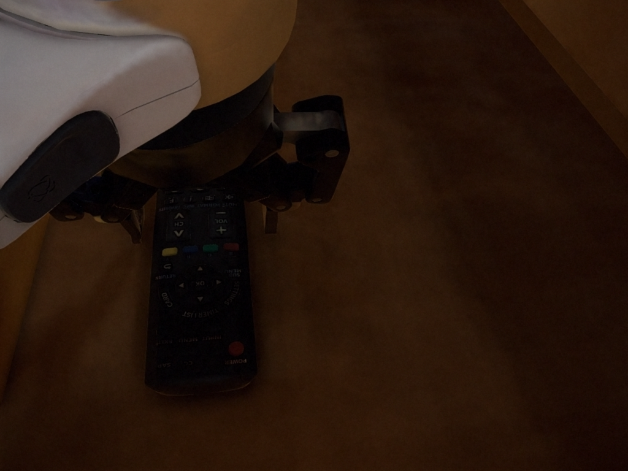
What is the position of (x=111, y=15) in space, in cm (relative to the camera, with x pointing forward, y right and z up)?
(11.4, -4.1, 4.5)

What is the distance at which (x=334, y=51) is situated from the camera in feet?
1.634

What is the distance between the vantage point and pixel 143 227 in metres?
0.341

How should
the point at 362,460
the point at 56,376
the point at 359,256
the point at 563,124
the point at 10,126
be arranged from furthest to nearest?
the point at 563,124
the point at 359,256
the point at 56,376
the point at 362,460
the point at 10,126

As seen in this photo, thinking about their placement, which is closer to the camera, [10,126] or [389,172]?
[10,126]

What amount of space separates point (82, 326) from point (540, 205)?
0.945ft

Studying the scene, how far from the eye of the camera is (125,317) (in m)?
0.296

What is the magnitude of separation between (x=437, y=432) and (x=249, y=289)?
11.3 centimetres

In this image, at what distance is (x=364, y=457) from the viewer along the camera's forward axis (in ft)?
0.823

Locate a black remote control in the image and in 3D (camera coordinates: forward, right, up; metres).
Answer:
(215, 341), at (0.262, -0.046, -0.049)

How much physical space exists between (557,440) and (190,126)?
216 mm

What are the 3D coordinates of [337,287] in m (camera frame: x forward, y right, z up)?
(0.316, 0.013, -0.029)

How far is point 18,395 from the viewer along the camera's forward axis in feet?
0.865

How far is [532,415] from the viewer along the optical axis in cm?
26.8

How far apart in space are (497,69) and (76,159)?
0.434 metres

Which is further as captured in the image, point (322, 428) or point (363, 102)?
point (363, 102)

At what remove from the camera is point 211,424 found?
0.847 ft

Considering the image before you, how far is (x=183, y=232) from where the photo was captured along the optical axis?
304mm
